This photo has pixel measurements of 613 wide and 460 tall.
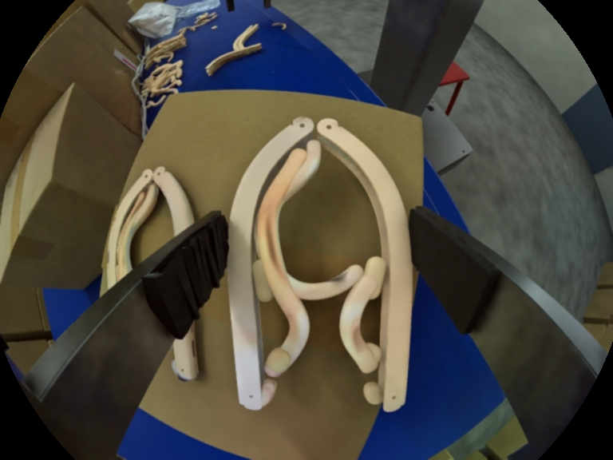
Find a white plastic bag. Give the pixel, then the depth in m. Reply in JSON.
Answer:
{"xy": [163, 24], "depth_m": 0.409}

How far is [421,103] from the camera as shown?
1.762 ft

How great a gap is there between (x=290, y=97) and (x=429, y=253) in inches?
5.09

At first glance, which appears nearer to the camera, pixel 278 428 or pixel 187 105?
pixel 278 428

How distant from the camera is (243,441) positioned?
9.0cm

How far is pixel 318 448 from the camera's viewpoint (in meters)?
0.088

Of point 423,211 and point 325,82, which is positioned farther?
point 325,82

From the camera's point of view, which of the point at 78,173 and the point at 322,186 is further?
the point at 78,173

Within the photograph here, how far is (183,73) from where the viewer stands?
0.373 m

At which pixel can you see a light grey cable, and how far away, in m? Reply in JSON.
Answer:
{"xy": [144, 119], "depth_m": 0.327}

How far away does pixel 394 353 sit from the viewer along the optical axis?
71 millimetres

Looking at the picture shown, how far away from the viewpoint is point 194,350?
0.101 meters

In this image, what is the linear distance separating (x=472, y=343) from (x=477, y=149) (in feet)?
4.707

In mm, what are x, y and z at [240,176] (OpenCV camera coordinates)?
(-38, -30, 123)

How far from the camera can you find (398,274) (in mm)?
77

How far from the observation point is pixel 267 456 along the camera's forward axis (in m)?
0.087

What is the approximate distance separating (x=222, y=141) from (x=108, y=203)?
188 mm

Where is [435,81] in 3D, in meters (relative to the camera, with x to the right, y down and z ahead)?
(0.349, -0.403, 0.444)

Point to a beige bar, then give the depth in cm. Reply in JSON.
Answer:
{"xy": [251, 49], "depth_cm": 36.0}

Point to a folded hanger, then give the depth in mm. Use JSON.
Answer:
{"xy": [175, 196], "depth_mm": 112}

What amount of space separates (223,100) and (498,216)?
153.3 cm
